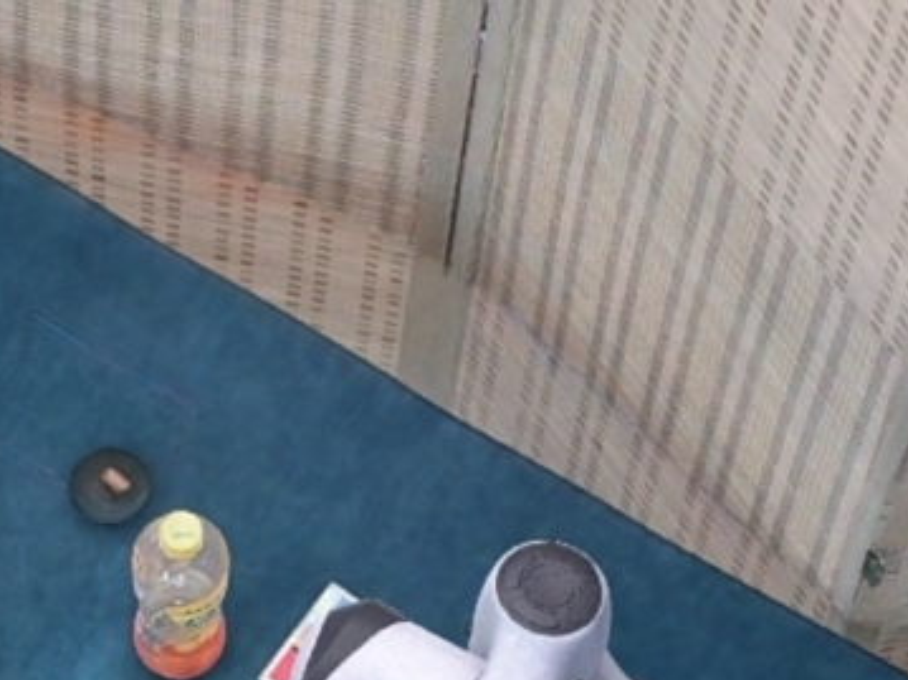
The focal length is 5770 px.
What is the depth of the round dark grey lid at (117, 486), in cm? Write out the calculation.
Actual span ~ 6.1 cm
Edges: (68, 486), (151, 486)
Apparent span = 151 - 68 = 83 px
Depth = focal length * actual span / apparent span = 5770 * 6.1 / 83 = 424.1 cm
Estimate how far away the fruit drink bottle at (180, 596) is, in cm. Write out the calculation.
Actual span ~ 5.9 cm
Edges: (139, 596), (222, 596)
Apparent span = 222 - 139 = 83 px
Depth = focal length * actual span / apparent span = 5770 * 5.9 / 83 = 410.2 cm
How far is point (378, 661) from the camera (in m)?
3.671
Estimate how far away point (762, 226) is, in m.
4.004
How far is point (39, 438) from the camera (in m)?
4.264
